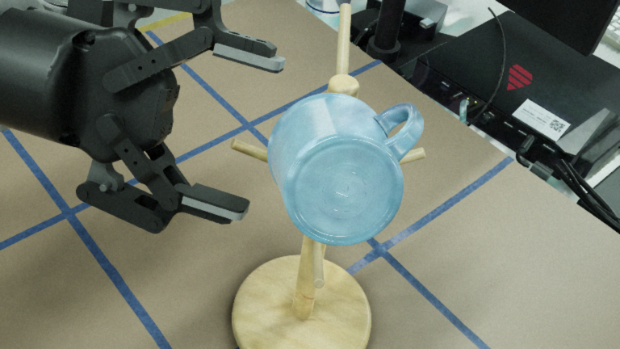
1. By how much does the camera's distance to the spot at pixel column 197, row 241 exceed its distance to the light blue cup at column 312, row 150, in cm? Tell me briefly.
That's about 33.2 centimeters.
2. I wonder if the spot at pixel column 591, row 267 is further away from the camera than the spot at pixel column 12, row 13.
yes
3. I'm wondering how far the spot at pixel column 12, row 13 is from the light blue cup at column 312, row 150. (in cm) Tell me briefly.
I get 19.2 centimeters.
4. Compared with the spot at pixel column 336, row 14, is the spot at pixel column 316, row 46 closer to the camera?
yes
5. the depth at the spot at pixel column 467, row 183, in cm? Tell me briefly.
Looks like 73.9 centimeters.
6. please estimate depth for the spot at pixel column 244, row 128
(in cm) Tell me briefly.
It's roughly 76.6 centimeters from the lens.
